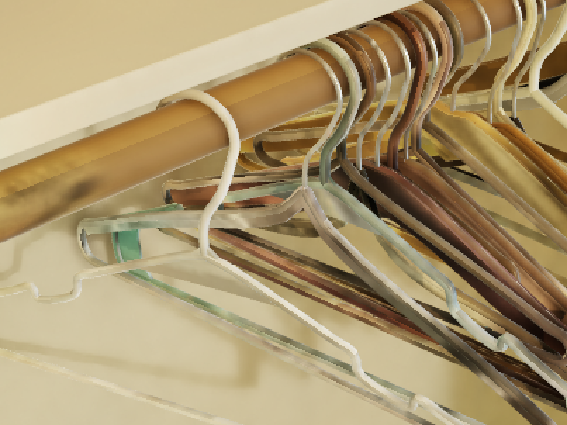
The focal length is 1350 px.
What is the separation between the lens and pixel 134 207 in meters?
1.036

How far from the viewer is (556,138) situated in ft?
4.439

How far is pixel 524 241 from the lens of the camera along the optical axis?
138.5cm

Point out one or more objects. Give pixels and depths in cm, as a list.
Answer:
- brown hanger [384, 328]: 89.6 cm

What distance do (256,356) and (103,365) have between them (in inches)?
6.53

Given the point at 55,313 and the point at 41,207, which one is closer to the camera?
the point at 41,207

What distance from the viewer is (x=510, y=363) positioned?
872mm

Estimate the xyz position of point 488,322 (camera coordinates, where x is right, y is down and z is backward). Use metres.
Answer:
(0.126, 0.068, -0.827)

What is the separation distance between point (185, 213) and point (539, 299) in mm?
245

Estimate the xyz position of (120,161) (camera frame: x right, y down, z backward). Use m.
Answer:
(-0.086, -0.027, -0.707)

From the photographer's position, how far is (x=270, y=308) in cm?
117.8

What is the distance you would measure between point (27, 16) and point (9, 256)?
0.292 metres

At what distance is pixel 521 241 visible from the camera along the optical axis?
4.532ft

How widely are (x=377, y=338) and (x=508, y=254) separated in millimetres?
464

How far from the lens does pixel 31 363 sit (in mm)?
919

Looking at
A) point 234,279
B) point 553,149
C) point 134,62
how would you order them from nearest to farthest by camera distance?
point 134,62
point 234,279
point 553,149

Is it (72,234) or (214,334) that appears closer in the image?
(72,234)

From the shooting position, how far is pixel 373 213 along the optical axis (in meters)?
0.856
